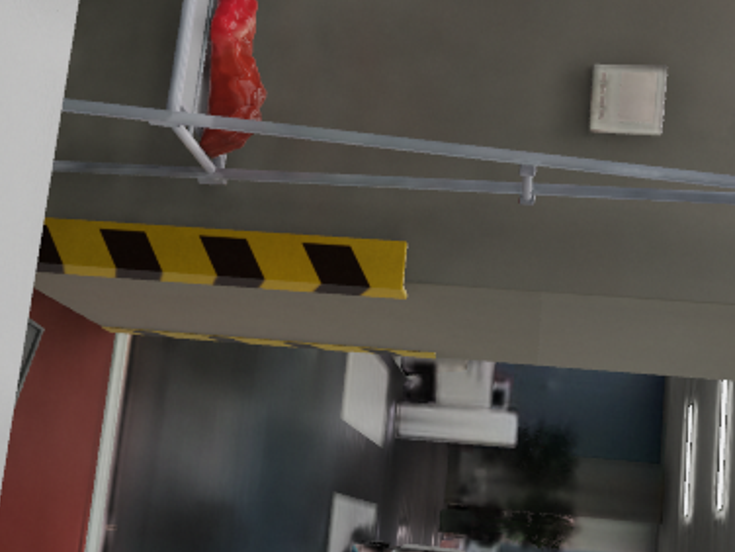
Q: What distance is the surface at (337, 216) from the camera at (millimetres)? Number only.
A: 2164
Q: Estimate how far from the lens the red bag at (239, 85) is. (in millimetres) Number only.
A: 1986
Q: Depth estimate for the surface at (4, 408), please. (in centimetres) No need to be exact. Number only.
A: 57
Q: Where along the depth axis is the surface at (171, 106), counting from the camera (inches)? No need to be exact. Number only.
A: 73
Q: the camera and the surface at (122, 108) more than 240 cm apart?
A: No.
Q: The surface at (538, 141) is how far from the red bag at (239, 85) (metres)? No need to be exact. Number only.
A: 0.53
